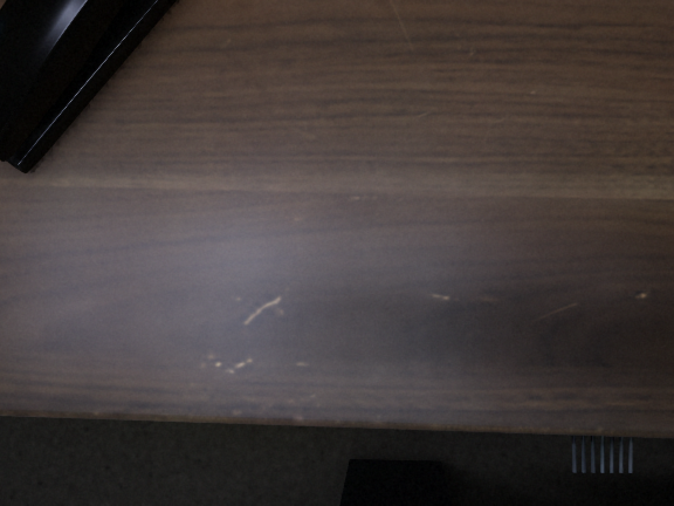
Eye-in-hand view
Input: distance camera the black stapler at (77, 52)
Tell me briefly.
Output: Roughly 13.8 inches.
Input: distance camera point (125, 42)
Tell me briefly.
Output: Roughly 14.7 inches.
Input: distance camera point (528, 445)
Tell me briefly.
Output: Roughly 48.5 inches.
Input: distance camera point (441, 49)
Tell me briefly.
Output: Roughly 14.8 inches.
Input: distance camera point (119, 212)
Tell me briefly.
Output: Roughly 15.2 inches.
